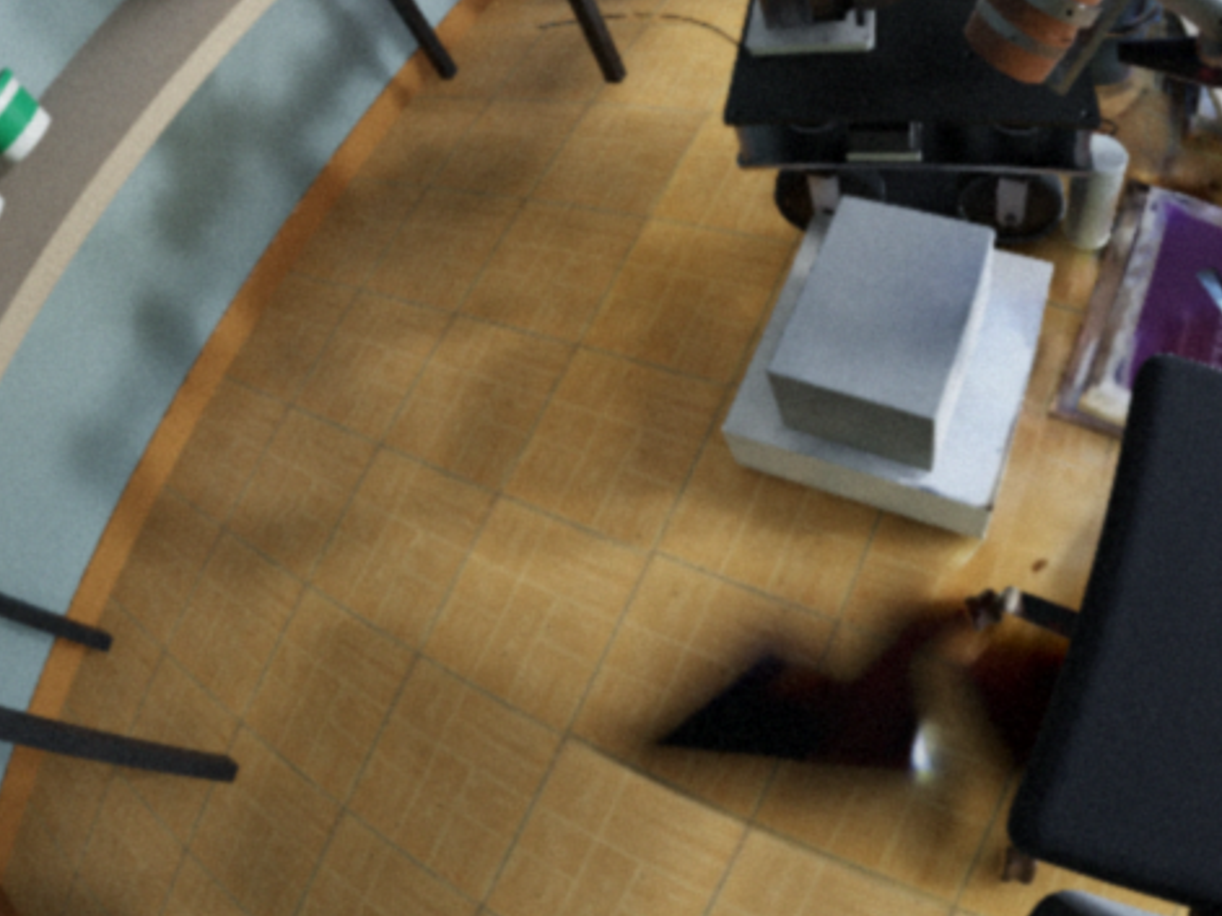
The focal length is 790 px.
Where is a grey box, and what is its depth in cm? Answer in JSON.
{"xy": [901, 343], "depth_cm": 91.1}
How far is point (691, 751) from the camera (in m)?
1.061
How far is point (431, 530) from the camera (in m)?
1.357
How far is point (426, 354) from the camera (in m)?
1.539
